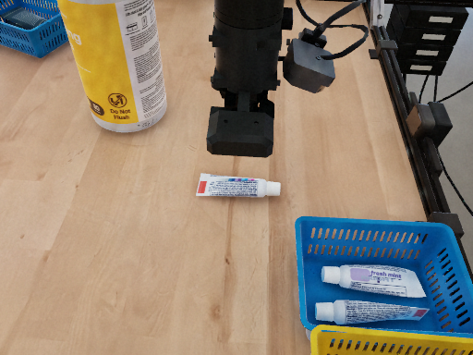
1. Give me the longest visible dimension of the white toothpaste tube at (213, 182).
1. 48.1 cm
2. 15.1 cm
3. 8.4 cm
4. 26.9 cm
3
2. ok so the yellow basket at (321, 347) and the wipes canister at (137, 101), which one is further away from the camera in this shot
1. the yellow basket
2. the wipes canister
2
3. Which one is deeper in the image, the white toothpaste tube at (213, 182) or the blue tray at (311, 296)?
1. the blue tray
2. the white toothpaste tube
2
